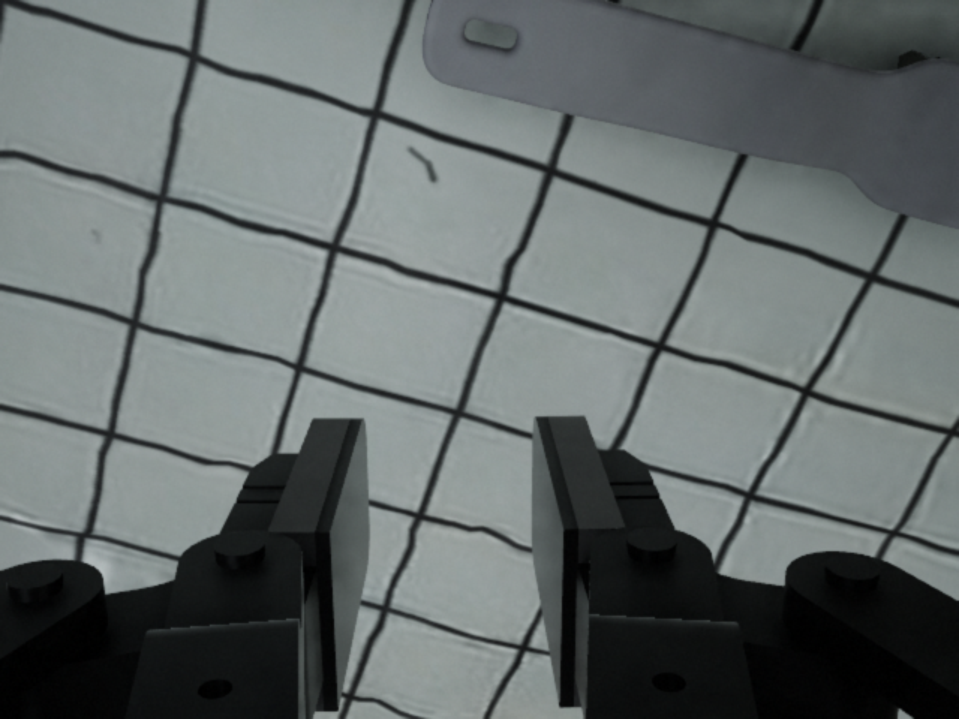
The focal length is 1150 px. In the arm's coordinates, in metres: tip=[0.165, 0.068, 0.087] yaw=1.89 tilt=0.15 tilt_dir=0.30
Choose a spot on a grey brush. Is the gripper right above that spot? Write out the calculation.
Grey brush: pixel (637, 87)
Going straight down, the gripper lands at: (453, 154)
Offset right in the image ~ 0.040 m
Offset up in the image ~ 0.027 m
Image right, in the arm's axes = (cos(yaw), sin(yaw)) = (cos(1.89), sin(1.89)) = (-0.314, 0.949)
Image up, in the arm's axes = (-sin(yaw), cos(yaw)) = (-0.949, -0.314)
Move = offset right * image right + offset up * image up = 0.040 * (-0.314, 0.949) + 0.027 * (-0.949, -0.314) = (-0.038, 0.029) m
New position = tip + move = (0.165, 0.068) + (-0.038, 0.029) = (0.127, 0.097) m
Length of the move = sqrt((-0.038)**2 + 0.029**2) = 0.048 m
Lined up (within 0.02 m)? 0.048 >= 0.02, so no
